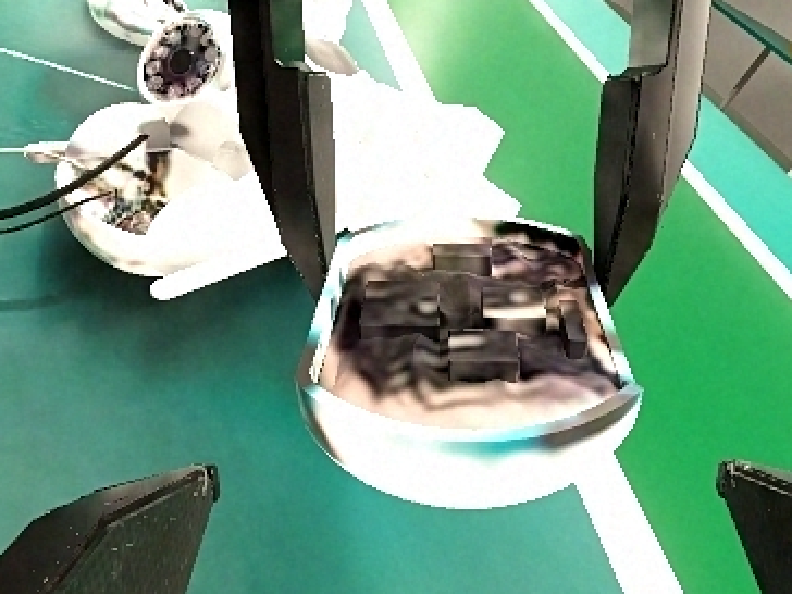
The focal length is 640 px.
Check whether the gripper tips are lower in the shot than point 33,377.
yes
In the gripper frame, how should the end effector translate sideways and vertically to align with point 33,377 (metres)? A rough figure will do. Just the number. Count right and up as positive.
[-0.16, -0.05]
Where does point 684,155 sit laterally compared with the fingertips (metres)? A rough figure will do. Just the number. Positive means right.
0.05
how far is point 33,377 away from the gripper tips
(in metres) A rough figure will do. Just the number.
0.23
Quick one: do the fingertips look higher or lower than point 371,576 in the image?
higher
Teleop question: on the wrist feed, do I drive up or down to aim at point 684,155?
up
